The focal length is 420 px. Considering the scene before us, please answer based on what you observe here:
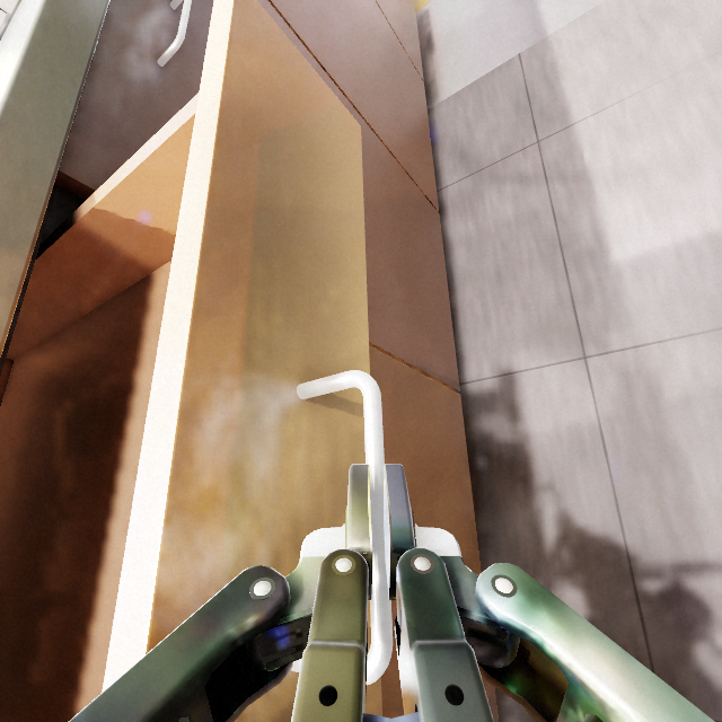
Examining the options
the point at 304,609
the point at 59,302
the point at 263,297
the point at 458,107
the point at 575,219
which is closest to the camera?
the point at 304,609

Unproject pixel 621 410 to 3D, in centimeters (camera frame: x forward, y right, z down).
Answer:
(80.7, 50.5, 9.5)

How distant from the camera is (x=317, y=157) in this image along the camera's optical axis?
230mm

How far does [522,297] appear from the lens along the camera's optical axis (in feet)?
3.24

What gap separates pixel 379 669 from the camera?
122mm

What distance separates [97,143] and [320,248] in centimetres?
28.3

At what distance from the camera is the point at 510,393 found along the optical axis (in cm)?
94.2

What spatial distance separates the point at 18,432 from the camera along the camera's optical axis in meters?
0.46

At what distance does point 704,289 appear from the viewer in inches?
30.79

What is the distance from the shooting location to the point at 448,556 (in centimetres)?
10.9

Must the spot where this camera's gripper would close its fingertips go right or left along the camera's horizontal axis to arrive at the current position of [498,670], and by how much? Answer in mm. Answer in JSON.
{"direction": "right", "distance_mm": 28}

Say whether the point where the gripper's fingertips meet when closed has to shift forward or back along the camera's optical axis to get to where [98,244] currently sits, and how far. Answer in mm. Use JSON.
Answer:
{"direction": "forward", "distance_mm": 185}

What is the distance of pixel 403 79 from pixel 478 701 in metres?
1.33

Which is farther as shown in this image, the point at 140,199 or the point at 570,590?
the point at 570,590

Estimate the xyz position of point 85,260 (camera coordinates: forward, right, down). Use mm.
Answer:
(351, -233, -85)

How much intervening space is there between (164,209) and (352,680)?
311 mm

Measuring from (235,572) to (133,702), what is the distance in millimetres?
56

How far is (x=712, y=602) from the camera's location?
26.00 inches

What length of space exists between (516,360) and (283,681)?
0.91 meters

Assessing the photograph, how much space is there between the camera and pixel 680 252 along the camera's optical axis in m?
0.82

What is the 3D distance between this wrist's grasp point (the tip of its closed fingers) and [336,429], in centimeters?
4.6

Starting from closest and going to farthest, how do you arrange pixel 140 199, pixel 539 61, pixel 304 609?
pixel 304 609
pixel 140 199
pixel 539 61

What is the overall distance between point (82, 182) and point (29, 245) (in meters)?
0.10

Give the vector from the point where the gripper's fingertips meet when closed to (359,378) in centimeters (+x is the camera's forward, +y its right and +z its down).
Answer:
(0.8, -0.6, -3.8)

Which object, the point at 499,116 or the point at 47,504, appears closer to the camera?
the point at 47,504

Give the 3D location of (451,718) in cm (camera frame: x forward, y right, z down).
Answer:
(6.9, 1.5, 5.9)

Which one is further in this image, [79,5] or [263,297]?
[79,5]
